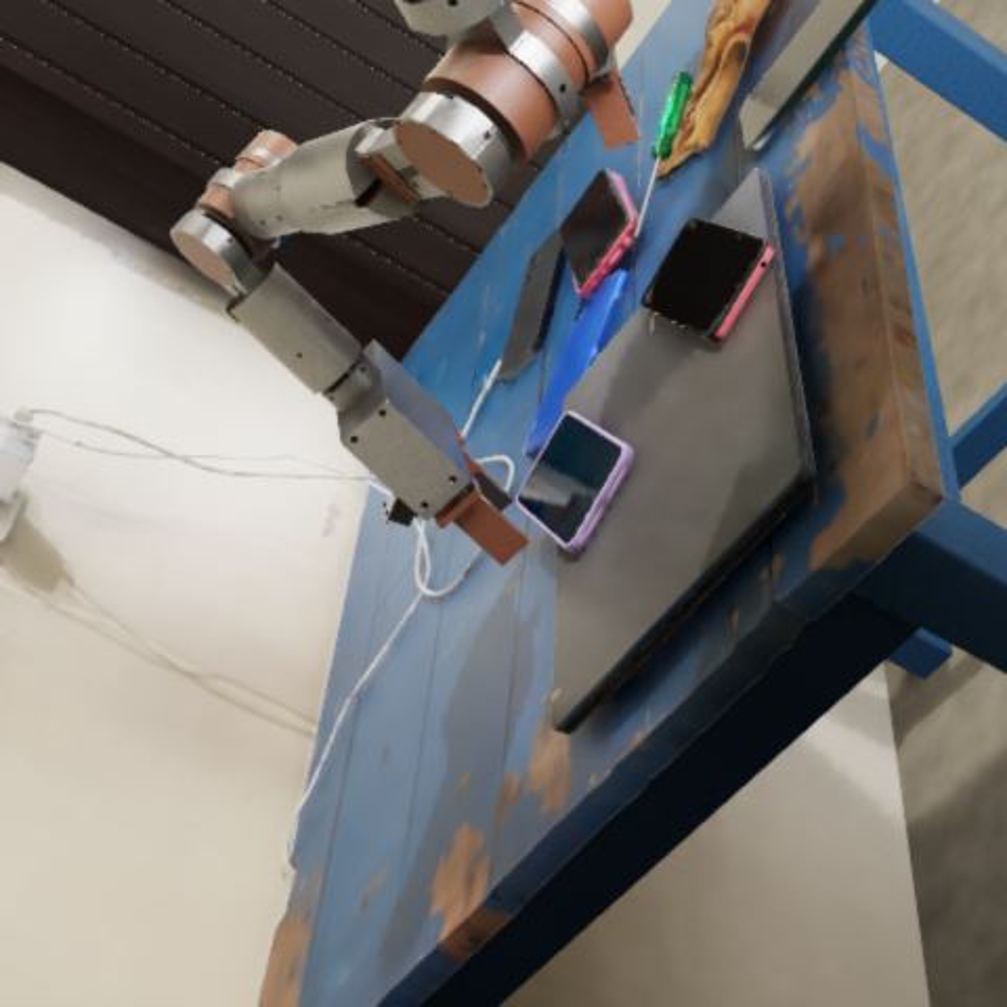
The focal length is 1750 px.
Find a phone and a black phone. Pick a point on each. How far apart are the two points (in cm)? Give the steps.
Phone: pixel (554, 491), depth ≈ 125.3 cm
Black phone: pixel (697, 273), depth ≈ 121.4 cm
Offset in the image plane ≈ 18.2 cm
Depth offset = 125.3 - 121.4 = 3.9 cm
Straight-line distance = √(offset in the image plane² + depth offset²) = √(18.2² + 3.9²) = 18.6 cm
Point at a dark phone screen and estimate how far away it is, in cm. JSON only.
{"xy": [598, 206], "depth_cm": 154.3}
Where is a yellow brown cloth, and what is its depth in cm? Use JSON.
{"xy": [722, 43], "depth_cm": 145.5}
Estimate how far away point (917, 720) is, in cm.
218.9
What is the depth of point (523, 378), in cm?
156.8
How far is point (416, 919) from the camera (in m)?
1.19
